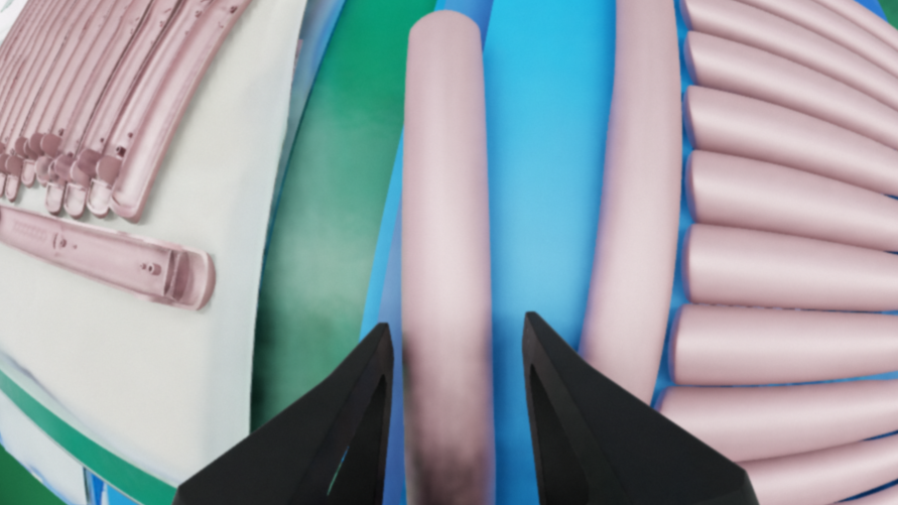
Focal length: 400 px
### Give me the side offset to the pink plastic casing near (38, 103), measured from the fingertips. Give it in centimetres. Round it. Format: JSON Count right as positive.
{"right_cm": -34}

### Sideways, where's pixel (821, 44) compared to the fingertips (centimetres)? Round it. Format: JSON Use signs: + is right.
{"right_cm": 18}

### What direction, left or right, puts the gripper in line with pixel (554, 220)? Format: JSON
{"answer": "right"}

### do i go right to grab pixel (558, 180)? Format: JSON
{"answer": true}

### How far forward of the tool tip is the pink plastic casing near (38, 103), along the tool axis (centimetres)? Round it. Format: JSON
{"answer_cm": 13}

